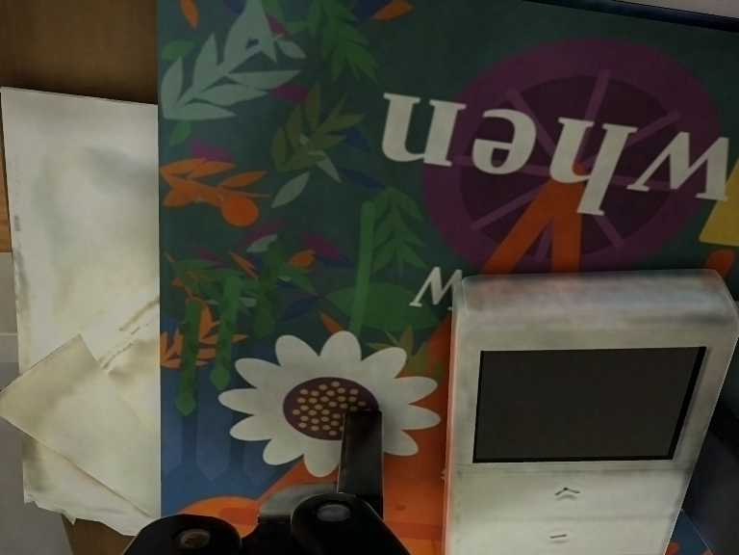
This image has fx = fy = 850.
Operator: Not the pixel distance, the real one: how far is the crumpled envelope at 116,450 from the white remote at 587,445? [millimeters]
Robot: Around 128 millimetres.
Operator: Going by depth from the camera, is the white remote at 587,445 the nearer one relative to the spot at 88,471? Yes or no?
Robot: yes
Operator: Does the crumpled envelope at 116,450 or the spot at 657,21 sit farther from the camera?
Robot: It's the crumpled envelope at 116,450.
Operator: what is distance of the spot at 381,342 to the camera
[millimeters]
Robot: About 145 millimetres.
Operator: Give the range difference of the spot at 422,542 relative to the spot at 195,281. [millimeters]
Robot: 47 millimetres farther.
